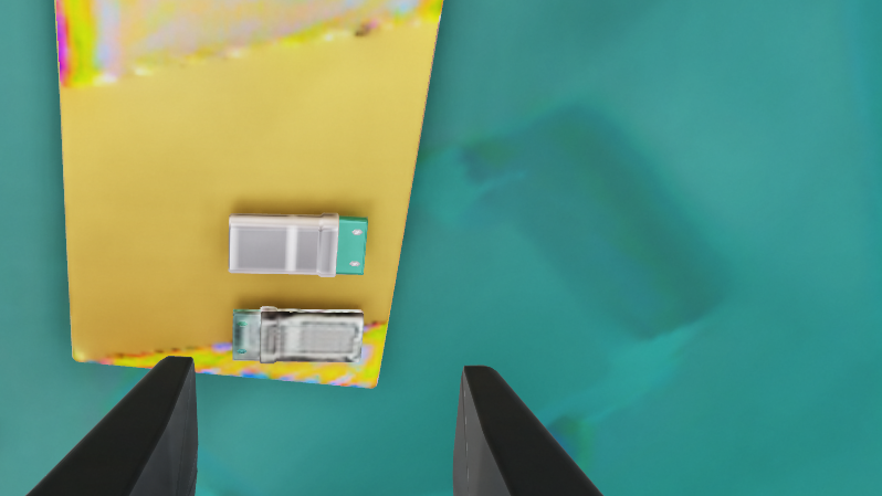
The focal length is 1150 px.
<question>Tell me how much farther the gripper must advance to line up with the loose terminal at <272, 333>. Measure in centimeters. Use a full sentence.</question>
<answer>In the gripper's forward direction, the gap from the tips to the loose terminal at <272, 333> measures 2.7 centimeters.</answer>
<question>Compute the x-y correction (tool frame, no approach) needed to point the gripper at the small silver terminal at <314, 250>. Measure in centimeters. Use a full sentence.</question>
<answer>Getting the TCP in line with the small silver terminal at <314, 250> takes 0.2 centimeters left and 0.2 centimeters up.</answer>
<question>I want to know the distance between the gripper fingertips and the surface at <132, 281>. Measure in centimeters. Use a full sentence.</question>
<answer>Right now, the surface at <132, 281> is 3.8 centimeters from the gripper tips.</answer>
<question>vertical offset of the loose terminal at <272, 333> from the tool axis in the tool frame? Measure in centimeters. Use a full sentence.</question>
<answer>The gripper's vertical error to the loose terminal at <272, 333>, expressed in its own frame, is 1.2 centimeters down.</answer>
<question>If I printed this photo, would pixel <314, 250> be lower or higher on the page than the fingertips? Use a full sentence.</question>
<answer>Pixel <314, 250> is higher in the photo.</answer>
